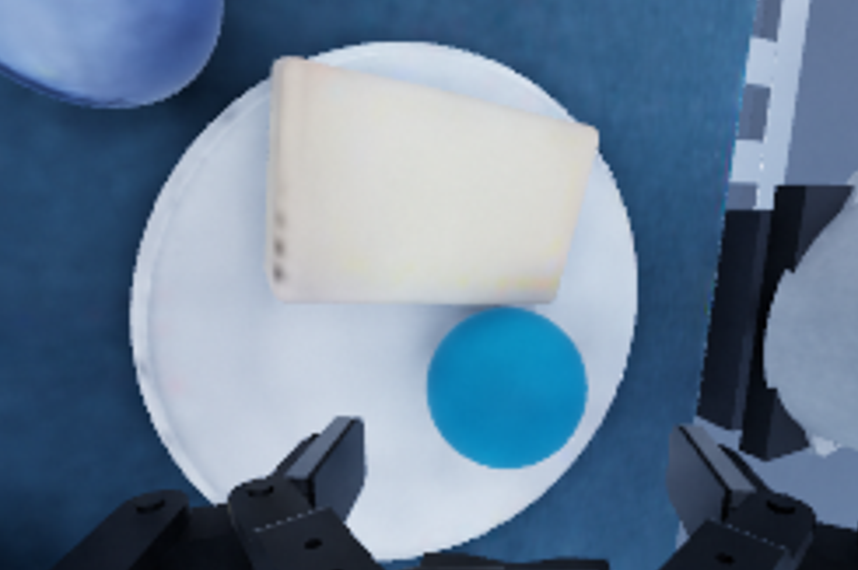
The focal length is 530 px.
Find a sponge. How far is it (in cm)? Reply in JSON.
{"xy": [369, 148], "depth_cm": 15.1}
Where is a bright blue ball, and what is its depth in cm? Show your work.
Pixel: (530, 375)
Edge pixels: (428, 388), (588, 388)
Apparent span = 588 − 428 = 160 px
Real span ≈ 5.8 cm
Distance from the camera = focal length × real span ÷ apparent span = 530 × 5.8 ÷ 160 = 19.2 cm
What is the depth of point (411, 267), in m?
0.173
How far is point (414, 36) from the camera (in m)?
0.194
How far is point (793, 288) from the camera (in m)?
0.303
